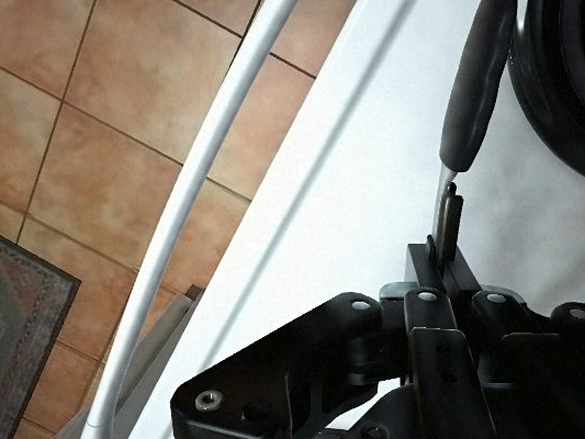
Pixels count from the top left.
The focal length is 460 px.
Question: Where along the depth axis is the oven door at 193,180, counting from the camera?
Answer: 32.5 centimeters

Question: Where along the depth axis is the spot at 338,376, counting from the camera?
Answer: 12.5 centimeters

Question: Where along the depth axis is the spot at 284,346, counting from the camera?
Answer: 10.0 centimeters

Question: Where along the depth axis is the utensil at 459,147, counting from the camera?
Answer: 12.5 centimeters

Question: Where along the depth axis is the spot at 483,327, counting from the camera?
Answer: 11.2 centimeters

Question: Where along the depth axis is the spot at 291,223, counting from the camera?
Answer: 25.8 centimeters

